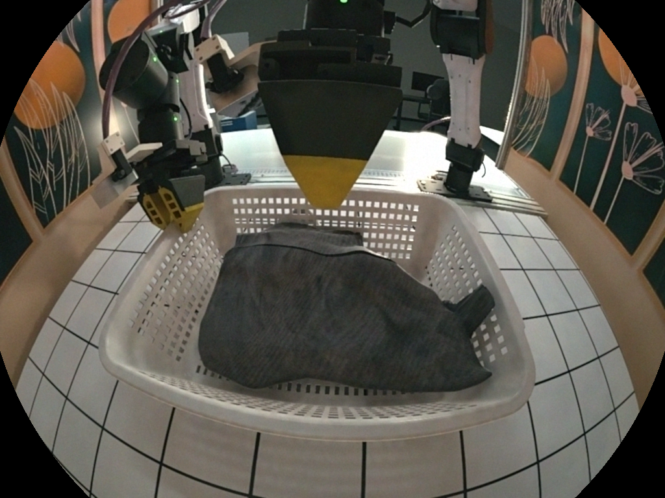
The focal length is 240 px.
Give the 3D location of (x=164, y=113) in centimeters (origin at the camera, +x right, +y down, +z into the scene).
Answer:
(-18.5, -15.0, 18.9)

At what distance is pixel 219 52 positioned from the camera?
10.8 centimetres

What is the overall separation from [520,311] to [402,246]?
0.715 feet

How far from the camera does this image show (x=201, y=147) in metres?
0.231

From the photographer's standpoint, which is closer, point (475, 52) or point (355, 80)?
point (355, 80)

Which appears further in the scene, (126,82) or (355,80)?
(126,82)

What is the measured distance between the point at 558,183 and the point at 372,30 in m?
0.687

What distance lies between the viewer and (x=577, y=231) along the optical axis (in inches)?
14.89

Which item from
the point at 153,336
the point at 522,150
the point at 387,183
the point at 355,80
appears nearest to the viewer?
the point at 355,80

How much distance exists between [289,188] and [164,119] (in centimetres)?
17.7

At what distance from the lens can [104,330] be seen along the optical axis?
12.8 cm

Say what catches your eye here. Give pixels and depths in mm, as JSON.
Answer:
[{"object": "white plastic basket", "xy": [125, 352], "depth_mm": 138}]

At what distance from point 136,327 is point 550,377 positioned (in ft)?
1.562

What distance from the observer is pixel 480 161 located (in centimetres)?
41.5

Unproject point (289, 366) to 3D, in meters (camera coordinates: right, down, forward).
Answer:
(-0.037, 0.103, 0.191)

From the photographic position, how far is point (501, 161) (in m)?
0.676

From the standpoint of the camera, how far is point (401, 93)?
79 millimetres

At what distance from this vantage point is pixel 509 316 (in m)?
0.151
